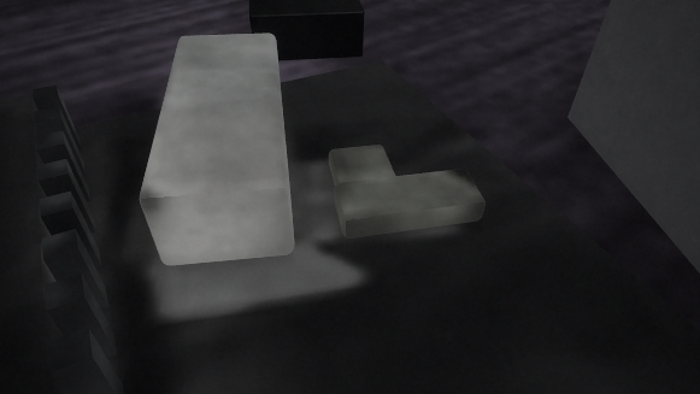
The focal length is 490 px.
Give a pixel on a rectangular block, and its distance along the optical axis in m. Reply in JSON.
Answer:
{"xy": [225, 119], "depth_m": 0.182}

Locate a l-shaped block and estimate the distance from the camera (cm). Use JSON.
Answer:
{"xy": [439, 204], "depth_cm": 18.3}

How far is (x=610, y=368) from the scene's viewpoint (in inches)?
5.75

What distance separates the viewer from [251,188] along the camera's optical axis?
154 mm

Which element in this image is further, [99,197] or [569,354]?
[99,197]

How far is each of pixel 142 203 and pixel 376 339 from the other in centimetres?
8.4

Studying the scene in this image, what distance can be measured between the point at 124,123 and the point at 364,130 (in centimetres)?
11.6

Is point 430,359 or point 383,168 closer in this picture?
point 430,359

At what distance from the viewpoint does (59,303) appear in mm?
127

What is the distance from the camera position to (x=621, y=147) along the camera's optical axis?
8.96 inches

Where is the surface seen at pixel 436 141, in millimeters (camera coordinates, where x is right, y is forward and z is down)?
(41, 233, -26)

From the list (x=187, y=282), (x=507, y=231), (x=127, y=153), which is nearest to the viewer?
(x=187, y=282)

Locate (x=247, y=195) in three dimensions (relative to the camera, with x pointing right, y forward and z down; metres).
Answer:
(-0.032, 0.154, 0.000)

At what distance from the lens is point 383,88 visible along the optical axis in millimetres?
270

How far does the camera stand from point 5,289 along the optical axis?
14.0 cm

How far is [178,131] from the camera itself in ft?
0.575

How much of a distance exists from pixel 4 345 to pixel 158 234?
5.0 cm

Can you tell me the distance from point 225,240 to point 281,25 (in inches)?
7.01

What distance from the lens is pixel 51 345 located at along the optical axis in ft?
0.387
